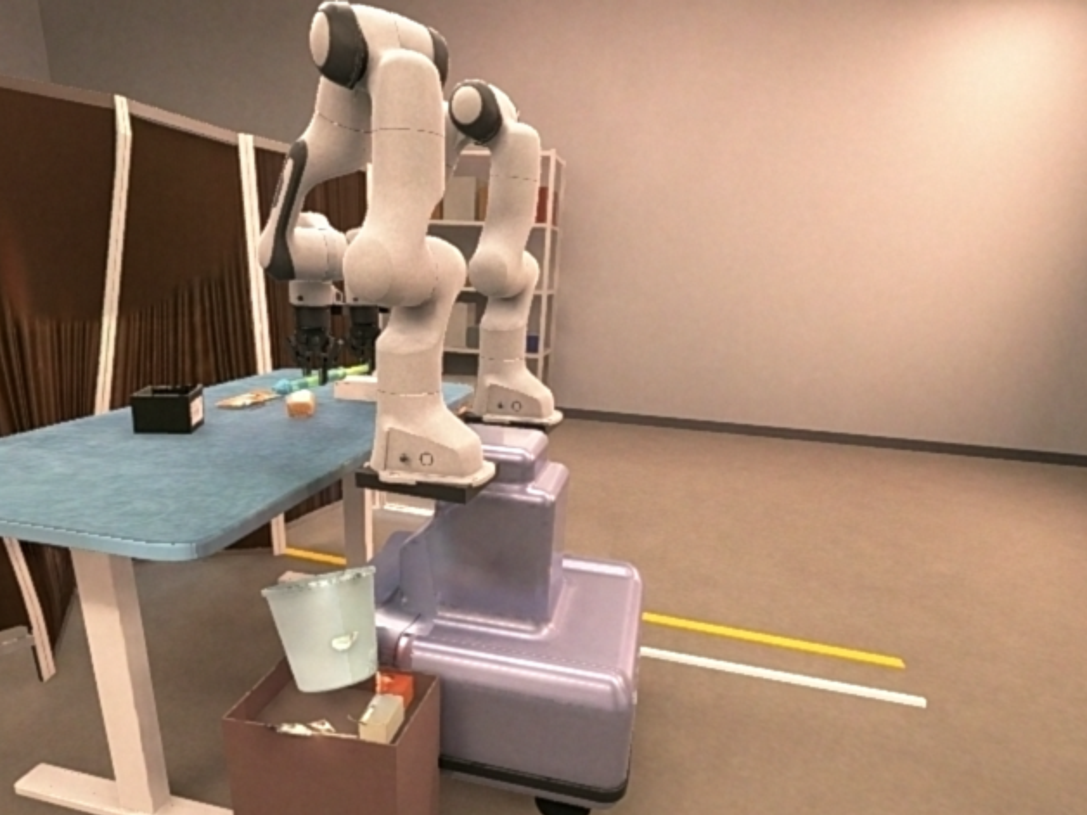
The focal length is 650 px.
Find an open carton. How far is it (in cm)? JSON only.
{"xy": [296, 741], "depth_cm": 108.2}
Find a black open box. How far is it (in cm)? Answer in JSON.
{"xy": [189, 417], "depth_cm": 137.3}
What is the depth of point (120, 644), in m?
1.171
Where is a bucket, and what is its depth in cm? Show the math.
Location: (315, 606)
Edges: (282, 641), (375, 621)
Apparent size = sqrt((375 - 282)^2 + (641 - 621)^2) = 95 px
True size ≈ 16.3 cm
Depth = focal length * true size / apparent size = 650 * 16.3 / 95 = 111.5 cm
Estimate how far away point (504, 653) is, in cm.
125.2
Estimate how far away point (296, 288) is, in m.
1.354
